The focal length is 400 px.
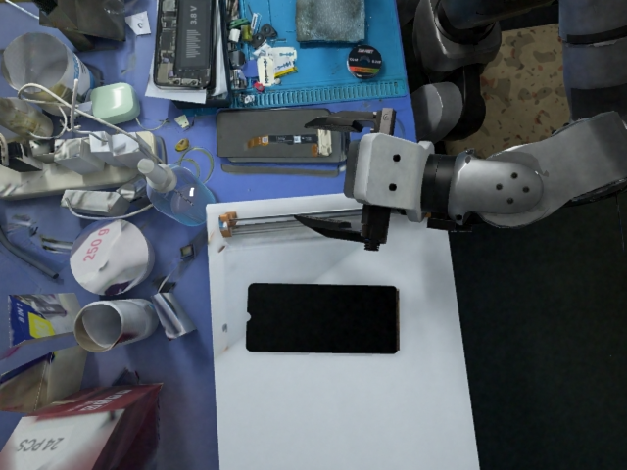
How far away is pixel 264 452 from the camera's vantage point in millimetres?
409

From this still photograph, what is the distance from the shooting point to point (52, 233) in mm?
529

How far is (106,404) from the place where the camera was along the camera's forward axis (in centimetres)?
41.5

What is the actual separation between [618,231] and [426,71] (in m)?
1.087

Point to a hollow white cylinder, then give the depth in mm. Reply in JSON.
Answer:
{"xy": [95, 318], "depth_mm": 452}

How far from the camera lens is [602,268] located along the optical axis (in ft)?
4.305

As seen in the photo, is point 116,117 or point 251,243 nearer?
point 251,243

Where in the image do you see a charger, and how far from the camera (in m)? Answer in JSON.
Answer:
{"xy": [63, 151], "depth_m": 0.462}

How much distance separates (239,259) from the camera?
1.425 feet

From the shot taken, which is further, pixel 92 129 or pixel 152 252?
pixel 92 129

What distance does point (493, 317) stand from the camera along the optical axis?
1.279 metres

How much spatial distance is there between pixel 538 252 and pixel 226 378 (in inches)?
48.33

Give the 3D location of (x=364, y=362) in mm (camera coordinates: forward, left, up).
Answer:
(424, -55, -137)

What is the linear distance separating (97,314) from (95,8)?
409 millimetres

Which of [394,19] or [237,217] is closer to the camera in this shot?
[237,217]

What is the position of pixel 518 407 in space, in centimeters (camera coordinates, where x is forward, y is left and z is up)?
(124.5, -64.4, -54.3)

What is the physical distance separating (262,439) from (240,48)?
19.97 inches

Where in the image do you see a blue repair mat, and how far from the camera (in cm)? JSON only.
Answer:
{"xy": [324, 79], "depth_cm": 56.7}

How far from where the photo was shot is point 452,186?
0.969 feet

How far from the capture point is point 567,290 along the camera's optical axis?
1.299 metres
